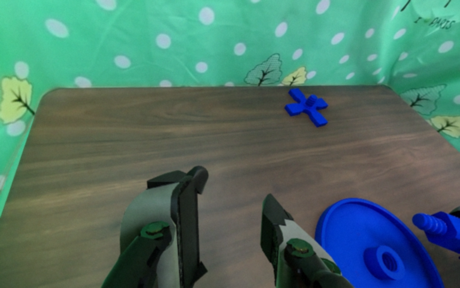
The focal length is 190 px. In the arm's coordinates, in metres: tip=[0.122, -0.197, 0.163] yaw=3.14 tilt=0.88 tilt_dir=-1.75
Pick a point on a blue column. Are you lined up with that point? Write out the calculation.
Blue column: at (445, 228)
Going straight down, the gripper lands at: (203, 246)
Error right in the picture ~ 0.292 m
Error up in the picture ~ 0.014 m
Picture right, in the arm's axes = (cos(yaw), sin(yaw)) = (cos(3.14), sin(3.14)) = (-1.000, 0.002)
Picture up, in the arm's axes = (-sin(yaw), cos(yaw)) = (-0.002, -1.000)
Move = error right * picture right + error up * picture up = 0.292 * (-1.000, 0.002) + 0.014 * (-0.002, -1.000) = (-0.292, -0.013) m
Goal = tip + move = (0.122, -0.197) + (-0.292, -0.013) = (-0.170, -0.210) m
Distance to move = sqrt((-0.292)**2 + (-0.013)**2) = 0.292 m
Lined up (within 0.02 m)? 0.292 >= 0.02, so no
